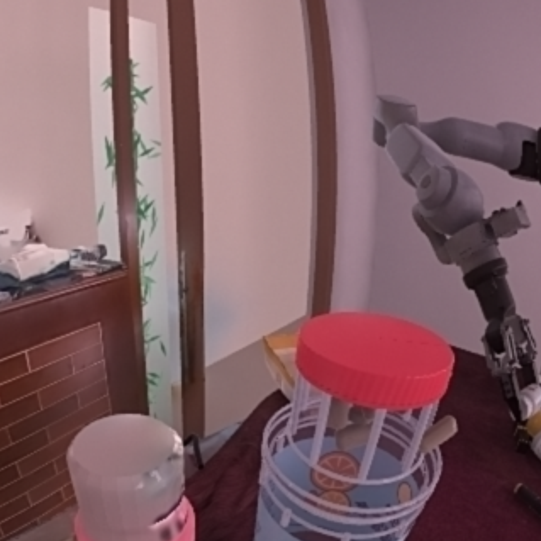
camera depth of the tall clear jar at column 346, row 440 = 163 mm.
depth to point column 363, row 373 = 153 mm.
point column 440, row 241 observed depth = 520 mm.
